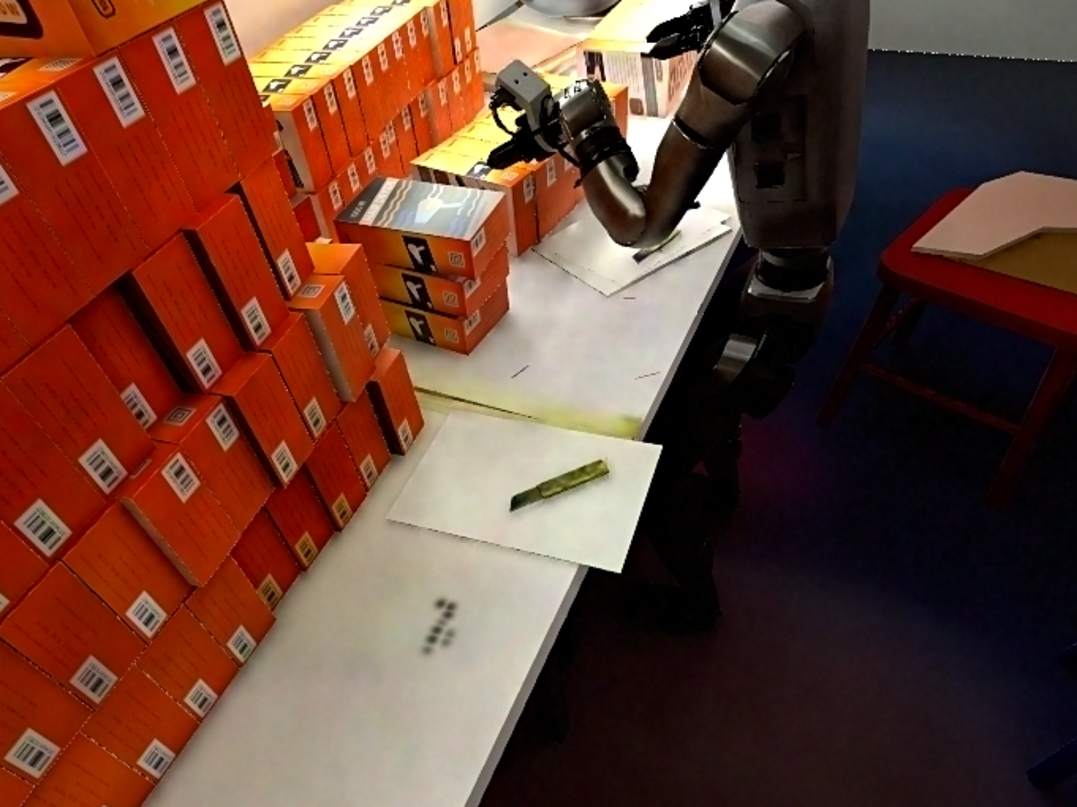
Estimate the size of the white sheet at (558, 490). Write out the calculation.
Actual size ≈ 25.5 cm
Edge pixels: (422, 459), (641, 509)
Size in the image = √((641 - 422)² + (509 - 459)²) = 225 px
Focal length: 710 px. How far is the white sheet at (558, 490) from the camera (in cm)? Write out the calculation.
Distance = focal length · actual size / size in the image = 710 · 25.5 / 225 = 80.5 cm
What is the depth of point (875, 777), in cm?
123.4
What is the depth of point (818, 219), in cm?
83.0
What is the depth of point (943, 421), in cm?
178.8
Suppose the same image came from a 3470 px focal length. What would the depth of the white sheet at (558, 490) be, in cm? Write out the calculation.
Distance = focal length · actual size / size in the image = 3470 · 25.5 / 225 = 393.3 cm
